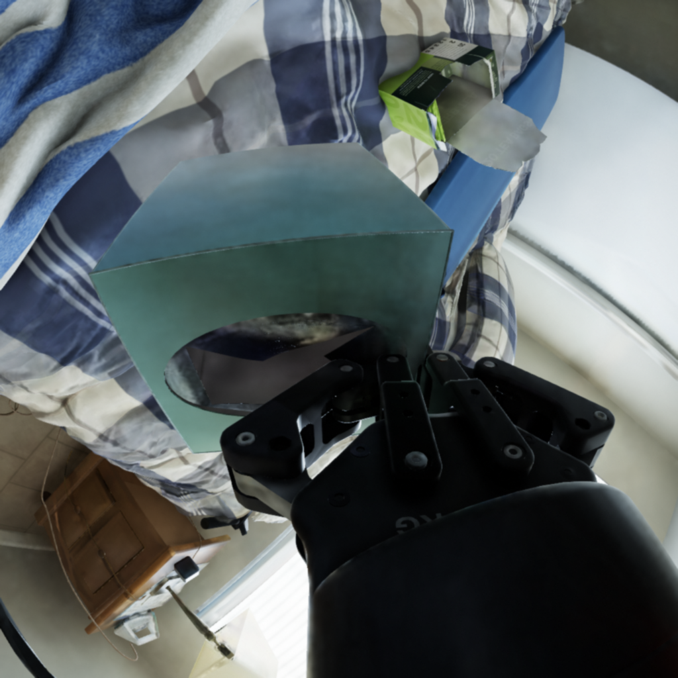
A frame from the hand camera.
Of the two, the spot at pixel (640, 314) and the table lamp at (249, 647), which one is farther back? spot at pixel (640, 314)
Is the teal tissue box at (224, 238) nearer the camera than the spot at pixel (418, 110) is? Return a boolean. True
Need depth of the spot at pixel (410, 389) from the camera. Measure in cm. 10.1
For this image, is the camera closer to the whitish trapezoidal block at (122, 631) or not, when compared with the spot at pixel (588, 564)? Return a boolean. False
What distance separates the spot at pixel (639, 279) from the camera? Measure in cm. 102.4
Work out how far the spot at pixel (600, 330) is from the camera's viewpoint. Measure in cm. 130.2
